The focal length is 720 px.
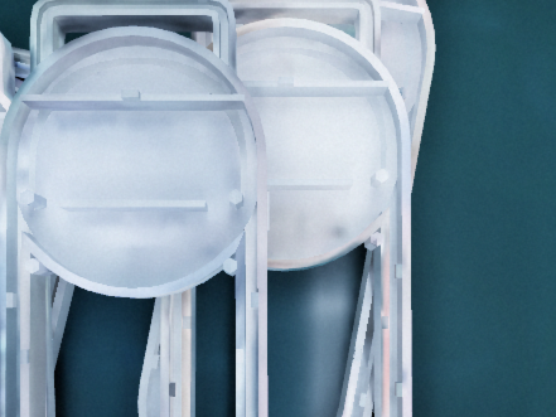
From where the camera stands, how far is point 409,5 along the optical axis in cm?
20.6

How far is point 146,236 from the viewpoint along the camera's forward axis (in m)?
0.177

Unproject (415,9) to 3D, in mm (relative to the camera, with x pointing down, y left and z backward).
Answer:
(-54, -37, -206)

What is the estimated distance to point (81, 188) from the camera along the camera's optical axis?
17.9cm

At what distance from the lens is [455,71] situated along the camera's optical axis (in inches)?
8.62

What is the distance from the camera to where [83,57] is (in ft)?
0.593

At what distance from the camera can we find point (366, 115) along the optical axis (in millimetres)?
196

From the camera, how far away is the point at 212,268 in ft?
0.555

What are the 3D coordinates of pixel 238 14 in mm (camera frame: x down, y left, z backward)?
(-50, 10, -196)

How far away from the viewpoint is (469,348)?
207 millimetres

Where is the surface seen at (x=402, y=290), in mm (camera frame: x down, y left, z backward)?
(21, -31, -182)

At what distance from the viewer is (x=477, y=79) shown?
21.9cm
